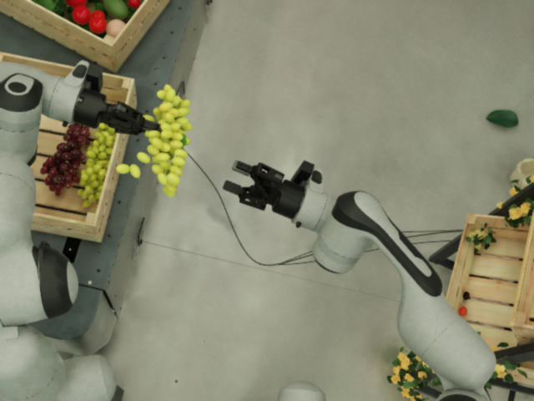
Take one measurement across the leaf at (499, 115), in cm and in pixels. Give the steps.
Actual size ~ 13.0 cm
Edges: (489, 112), (517, 122)
Size in pixels = sqrt((517 - 489)**2 + (122 - 112)**2) = 30 px
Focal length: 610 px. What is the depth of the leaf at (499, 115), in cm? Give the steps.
Depth = focal length * actual size / size in pixels = 610 * 13.0 / 30 = 264.3 cm
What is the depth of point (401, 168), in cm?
239.7
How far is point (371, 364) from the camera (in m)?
2.106
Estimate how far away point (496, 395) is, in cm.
213.3
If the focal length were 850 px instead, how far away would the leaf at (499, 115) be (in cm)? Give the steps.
Depth = focal length * actual size / size in pixels = 850 * 13.0 / 30 = 368.3 cm
